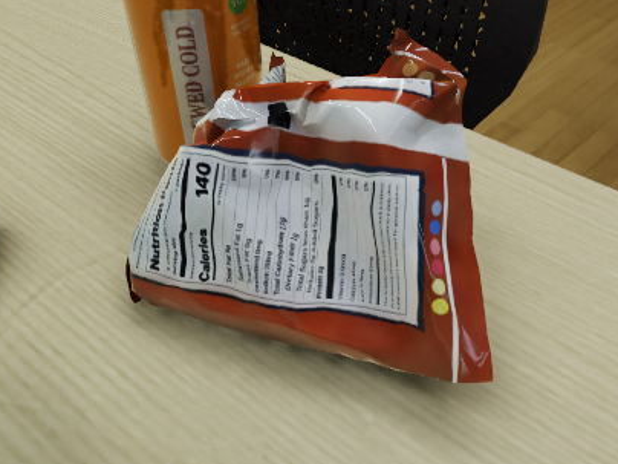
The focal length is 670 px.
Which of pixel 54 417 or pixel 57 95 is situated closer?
pixel 54 417

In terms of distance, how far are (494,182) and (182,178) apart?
0.525 ft

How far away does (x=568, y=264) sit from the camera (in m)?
0.284

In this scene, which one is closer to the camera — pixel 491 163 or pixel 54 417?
pixel 54 417

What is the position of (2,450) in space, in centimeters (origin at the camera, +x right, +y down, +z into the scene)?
(-10.5, 7.5, 22.7)

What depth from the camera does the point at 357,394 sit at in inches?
9.44

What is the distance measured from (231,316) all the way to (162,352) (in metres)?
0.033

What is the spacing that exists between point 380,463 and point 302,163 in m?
0.105

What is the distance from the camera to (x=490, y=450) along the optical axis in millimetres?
223

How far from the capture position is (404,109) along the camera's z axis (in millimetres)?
216

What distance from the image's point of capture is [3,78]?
404 mm

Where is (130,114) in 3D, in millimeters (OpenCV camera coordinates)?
(-100, -66, 373)

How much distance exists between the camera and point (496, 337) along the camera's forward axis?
25.7 cm

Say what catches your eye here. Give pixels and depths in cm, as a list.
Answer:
- red candy bag [377,205]: 21.6 cm

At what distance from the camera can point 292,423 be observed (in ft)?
0.761

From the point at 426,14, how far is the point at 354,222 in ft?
1.427

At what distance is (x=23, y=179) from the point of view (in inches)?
13.12

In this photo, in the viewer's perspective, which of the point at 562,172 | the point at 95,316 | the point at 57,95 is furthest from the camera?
the point at 57,95
